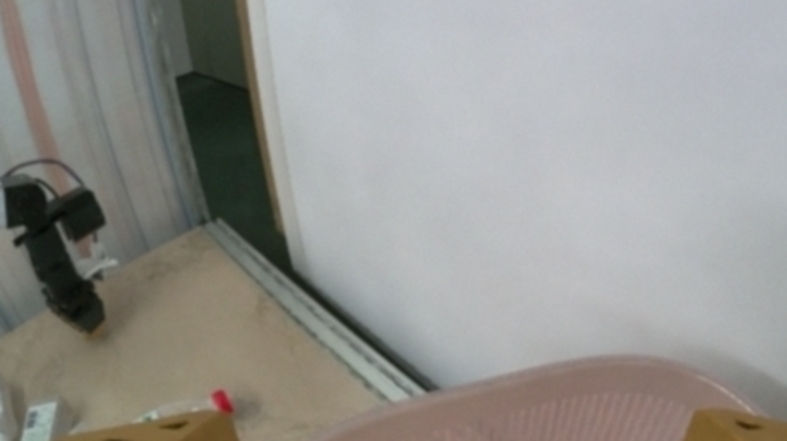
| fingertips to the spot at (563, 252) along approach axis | 0.29 metres |
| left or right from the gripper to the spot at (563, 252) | right |
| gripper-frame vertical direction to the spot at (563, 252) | down |
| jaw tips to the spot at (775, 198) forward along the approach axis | 0.18 metres |
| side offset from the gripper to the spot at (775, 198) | 0.18 metres to the right |
